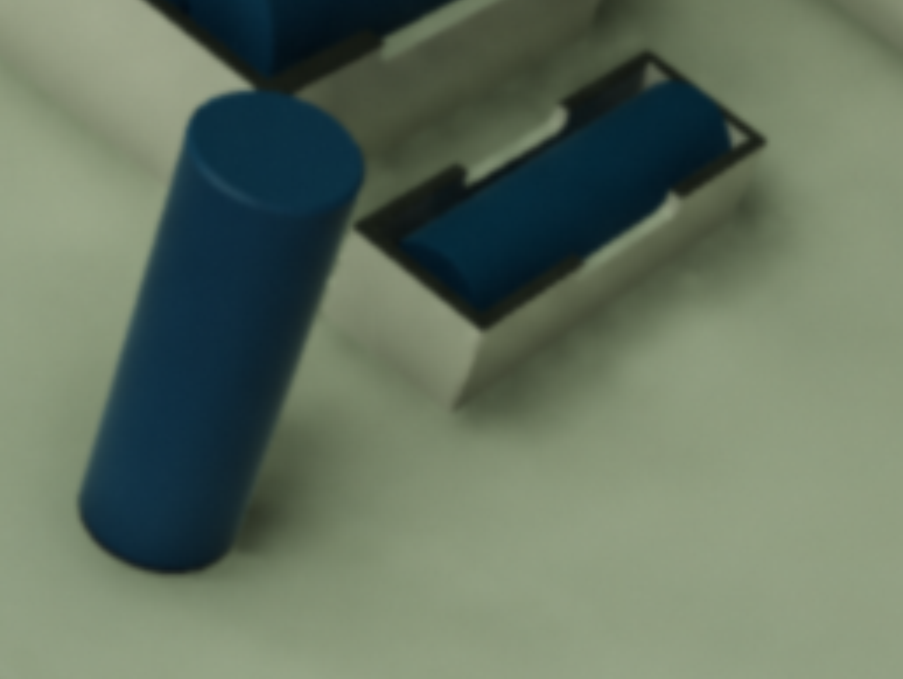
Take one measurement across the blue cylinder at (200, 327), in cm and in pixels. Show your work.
Real size ≈ 1.6 cm
Edges: (133, 305), (300, 360)
Size in pixels = √((300 − 133)² + (360 − 305)²) = 176 px
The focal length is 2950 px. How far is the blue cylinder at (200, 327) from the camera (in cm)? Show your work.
Distance = focal length × real size / size in pixels = 2950 × 1.6 / 176 = 26.8 cm
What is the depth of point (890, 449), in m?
0.336
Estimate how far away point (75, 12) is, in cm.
31.9
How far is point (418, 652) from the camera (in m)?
0.290
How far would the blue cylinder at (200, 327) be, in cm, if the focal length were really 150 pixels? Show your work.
Distance = focal length × real size / size in pixels = 150 × 1.6 / 176 = 1.4 cm
